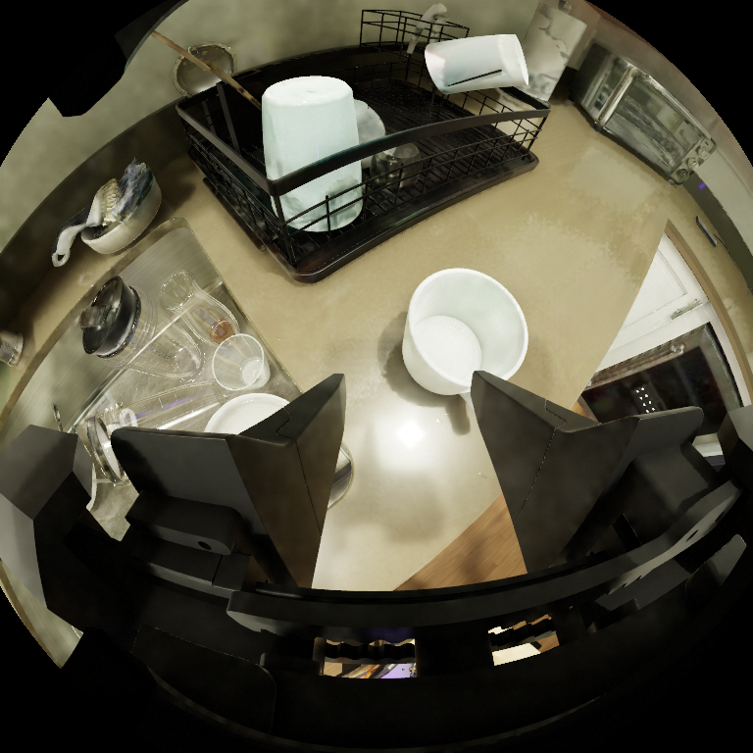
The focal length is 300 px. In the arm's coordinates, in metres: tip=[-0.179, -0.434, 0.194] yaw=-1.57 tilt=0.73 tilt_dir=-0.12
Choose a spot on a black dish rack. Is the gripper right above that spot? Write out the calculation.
Black dish rack: at (437, 128)
Spot straight below the gripper: (378, 420)
Error right in the image ≈ 0.050 m
Error up in the image ≈ 0.241 m
Image right, in the arm's axes = (cos(yaw), sin(yaw)) = (cos(-1.57), sin(-1.57)) = (0.001, -1.000)
Image up, in the arm's axes = (-sin(yaw), cos(yaw)) = (1.000, 0.001)
Move = error right * image right + error up * image up = 0.050 * (0.001, -1.000) + 0.241 * (1.000, 0.001) = (0.241, -0.050) m
Target = tip + move = (-0.179, -0.434) + (0.241, -0.050) = (0.062, -0.484) m
Length of the move = sqrt(0.241^2 + (-0.050)^2) = 0.246 m
Lined up (within 0.02 m)? 0.246 >= 0.02, so no
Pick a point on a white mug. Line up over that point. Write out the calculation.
White mug: at (443, 308)
Spot straight below the gripper: (378, 420)
Error right in the image ≈ 0.057 m
Error up in the image ≈ 0.094 m
Image right, in the arm's axes = (cos(yaw), sin(yaw)) = (cos(-1.57), sin(-1.57)) = (0.001, -1.000)
Image up, in the arm's axes = (-sin(yaw), cos(yaw)) = (1.000, 0.001)
Move = error right * image right + error up * image up = 0.057 * (0.001, -1.000) + 0.094 * (1.000, 0.001) = (0.094, -0.057) m
Target = tip + move = (-0.179, -0.434) + (0.094, -0.057) = (-0.085, -0.491) m
Length of the move = sqrt(0.094^2 + (-0.057)^2) = 0.110 m
Already lined up (within 0.02 m)? 0.110 >= 0.02, so no
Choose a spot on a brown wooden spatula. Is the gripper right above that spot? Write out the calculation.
Brown wooden spatula: at (249, 96)
Spot straight below the gripper: (378, 420)
Error right in the image ≈ -0.159 m
Error up in the image ≈ 0.369 m
Image right, in the arm's axes = (cos(yaw), sin(yaw)) = (cos(-1.57), sin(-1.57)) = (0.001, -1.000)
Image up, in the arm's axes = (-sin(yaw), cos(yaw)) = (1.000, 0.001)
Move = error right * image right + error up * image up = -0.159 * (0.001, -1.000) + 0.369 * (1.000, 0.001) = (0.369, 0.159) m
Target = tip + move = (-0.179, -0.434) + (0.369, 0.159) = (0.190, -0.275) m
Length of the move = sqrt(0.369^2 + 0.159^2) = 0.402 m
Lined up (within 0.02 m)? 0.402 >= 0.02, so no
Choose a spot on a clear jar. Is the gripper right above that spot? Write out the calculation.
Clear jar: at (163, 351)
Spot straight below the gripper: (378, 420)
Error right in the image ≈ -0.266 m
Error up in the image ≈ 0.088 m
Image right, in the arm's axes = (cos(yaw), sin(yaw)) = (cos(-1.57), sin(-1.57)) = (0.001, -1.000)
Image up, in the arm's axes = (-sin(yaw), cos(yaw)) = (1.000, 0.001)
Move = error right * image right + error up * image up = -0.266 * (0.001, -1.000) + 0.088 * (1.000, 0.001) = (0.088, 0.266) m
Target = tip + move = (-0.179, -0.434) + (0.088, 0.266) = (-0.091, -0.168) m
Length of the move = sqrt(0.088^2 + 0.266^2) = 0.280 m
Lined up (within 0.02 m)? 0.280 >= 0.02, so no
